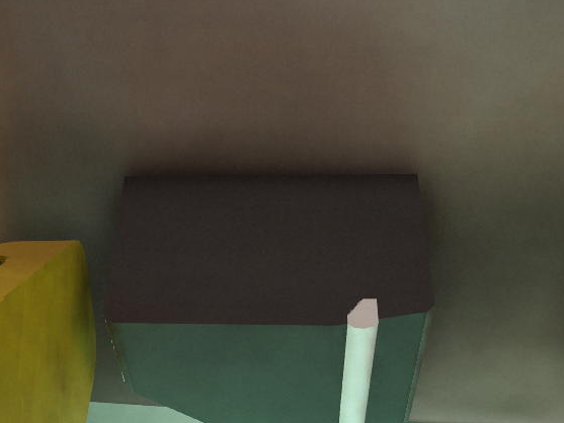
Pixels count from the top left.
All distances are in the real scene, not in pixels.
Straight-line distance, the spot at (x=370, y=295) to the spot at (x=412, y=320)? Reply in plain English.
Roughly 0.004 m in a straight line.
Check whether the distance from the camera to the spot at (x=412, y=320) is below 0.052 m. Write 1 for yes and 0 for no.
0
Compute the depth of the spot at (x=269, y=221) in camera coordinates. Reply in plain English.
That's 0.077 m.
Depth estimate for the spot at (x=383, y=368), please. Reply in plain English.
Somewhere near 0.077 m.
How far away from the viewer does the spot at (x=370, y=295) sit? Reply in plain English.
Approximately 0.072 m.
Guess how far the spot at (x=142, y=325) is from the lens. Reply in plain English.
I'd say 0.071 m.
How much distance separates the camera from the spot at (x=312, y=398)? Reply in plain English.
Around 0.080 m.
